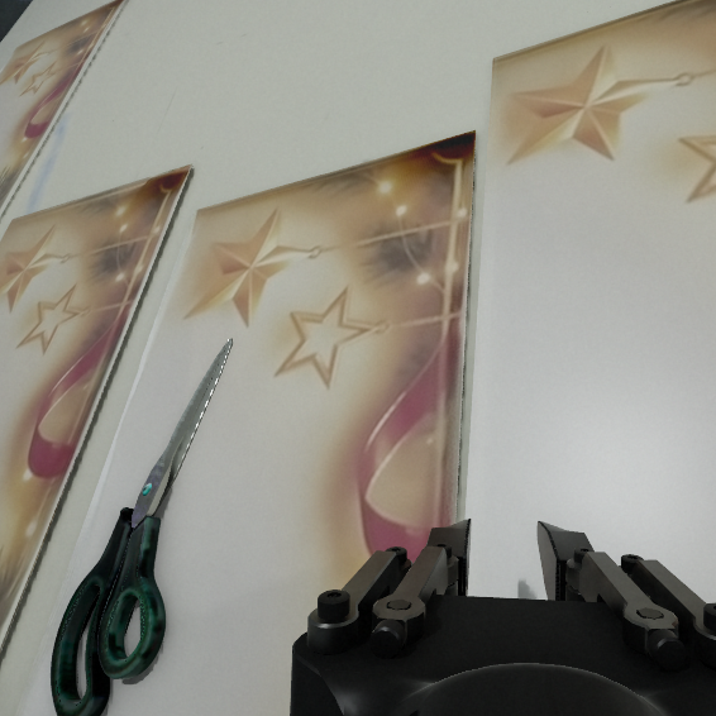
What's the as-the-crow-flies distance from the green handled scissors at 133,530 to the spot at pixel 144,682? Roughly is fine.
3 in
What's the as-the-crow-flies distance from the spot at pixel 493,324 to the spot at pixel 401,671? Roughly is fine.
10 in
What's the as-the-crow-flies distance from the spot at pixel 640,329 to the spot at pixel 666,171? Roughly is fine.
4 in
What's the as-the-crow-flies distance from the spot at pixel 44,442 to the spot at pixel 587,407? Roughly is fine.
17 in
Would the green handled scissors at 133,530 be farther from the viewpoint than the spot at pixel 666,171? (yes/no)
yes
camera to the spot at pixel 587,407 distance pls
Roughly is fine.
11 in
